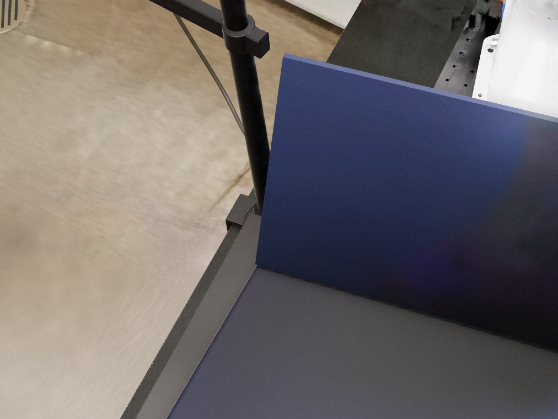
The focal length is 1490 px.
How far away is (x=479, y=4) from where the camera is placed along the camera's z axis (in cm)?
203.1

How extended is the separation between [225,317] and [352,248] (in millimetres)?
172

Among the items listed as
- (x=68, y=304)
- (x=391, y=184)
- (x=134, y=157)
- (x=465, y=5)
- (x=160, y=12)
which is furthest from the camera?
(x=160, y=12)

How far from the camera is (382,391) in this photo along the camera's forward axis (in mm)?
1562

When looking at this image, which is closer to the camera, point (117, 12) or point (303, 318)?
point (303, 318)

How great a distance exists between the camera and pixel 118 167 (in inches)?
114.02

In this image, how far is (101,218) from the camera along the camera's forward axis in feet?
9.270

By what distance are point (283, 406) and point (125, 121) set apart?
148.8 centimetres

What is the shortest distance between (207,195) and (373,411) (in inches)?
52.20

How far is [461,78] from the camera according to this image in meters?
1.956

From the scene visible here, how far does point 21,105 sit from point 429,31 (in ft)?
4.043

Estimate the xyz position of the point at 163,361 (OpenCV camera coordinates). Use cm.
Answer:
(-13.6, 17.8, 175.1)

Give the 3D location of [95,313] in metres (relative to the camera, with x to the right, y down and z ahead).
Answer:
(-0.333, 0.188, 2.702)

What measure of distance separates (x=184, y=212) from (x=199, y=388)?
4.104 feet

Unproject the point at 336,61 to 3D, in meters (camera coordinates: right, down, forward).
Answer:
(0.077, -0.200, 2.007)

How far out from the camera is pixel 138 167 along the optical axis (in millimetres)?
2891

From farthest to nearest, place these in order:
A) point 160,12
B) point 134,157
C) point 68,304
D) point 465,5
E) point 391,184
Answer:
point 160,12, point 134,157, point 68,304, point 465,5, point 391,184

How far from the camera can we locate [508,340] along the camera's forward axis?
1586 millimetres

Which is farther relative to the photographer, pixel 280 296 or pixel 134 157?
pixel 134 157

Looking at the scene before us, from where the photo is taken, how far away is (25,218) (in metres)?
2.847

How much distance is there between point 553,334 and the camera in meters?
1.562

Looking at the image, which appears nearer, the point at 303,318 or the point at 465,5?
the point at 303,318

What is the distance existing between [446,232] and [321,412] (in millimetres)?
227
